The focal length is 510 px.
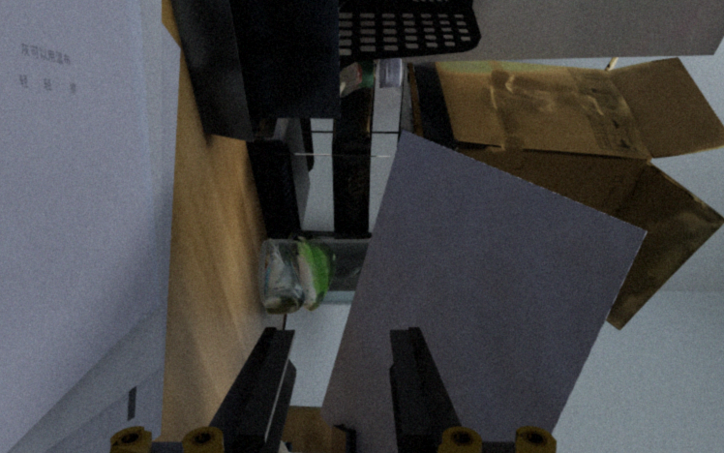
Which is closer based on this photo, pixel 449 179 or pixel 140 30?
pixel 140 30

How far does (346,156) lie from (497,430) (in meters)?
0.427

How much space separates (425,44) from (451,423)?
57.0cm

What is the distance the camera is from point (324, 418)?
51.2cm

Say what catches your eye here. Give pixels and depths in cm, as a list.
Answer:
- black file organizer (238, 73): 44.5 cm
- snack bag (281, 306): 75.2 cm

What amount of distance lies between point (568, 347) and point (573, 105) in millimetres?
541

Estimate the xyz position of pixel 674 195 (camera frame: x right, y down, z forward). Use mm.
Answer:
(420, -42, 689)

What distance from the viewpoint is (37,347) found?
0.213 m

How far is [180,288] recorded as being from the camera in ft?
1.371

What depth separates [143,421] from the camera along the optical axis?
340 millimetres

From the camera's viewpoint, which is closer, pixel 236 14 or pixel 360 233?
pixel 236 14

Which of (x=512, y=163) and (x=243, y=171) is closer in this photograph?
(x=243, y=171)

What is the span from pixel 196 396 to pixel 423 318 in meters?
0.219

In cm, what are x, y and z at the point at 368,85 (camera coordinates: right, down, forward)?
(0.8, -18.6, 67.5)

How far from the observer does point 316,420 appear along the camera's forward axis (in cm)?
191.0

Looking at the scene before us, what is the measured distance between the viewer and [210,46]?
1.393 feet

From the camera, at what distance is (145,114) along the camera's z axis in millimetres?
333

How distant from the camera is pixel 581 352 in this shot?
1.007 feet
